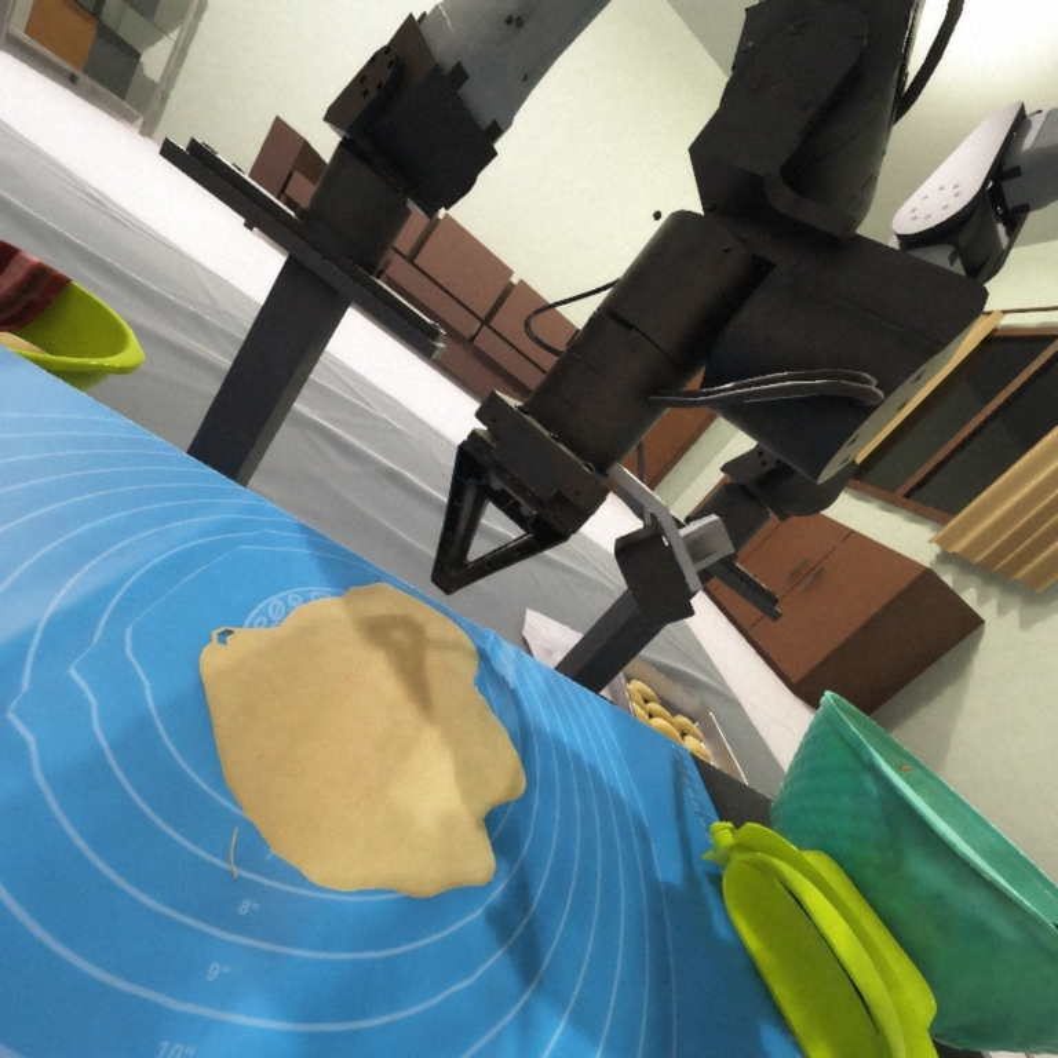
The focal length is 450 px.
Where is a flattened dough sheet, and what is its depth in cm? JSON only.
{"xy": [342, 758], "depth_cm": 15.7}
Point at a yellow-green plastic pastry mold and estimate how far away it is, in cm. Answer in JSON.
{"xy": [825, 1000], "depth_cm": 20.9}
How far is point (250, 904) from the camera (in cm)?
11.0
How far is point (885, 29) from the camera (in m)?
0.148
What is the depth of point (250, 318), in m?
1.167
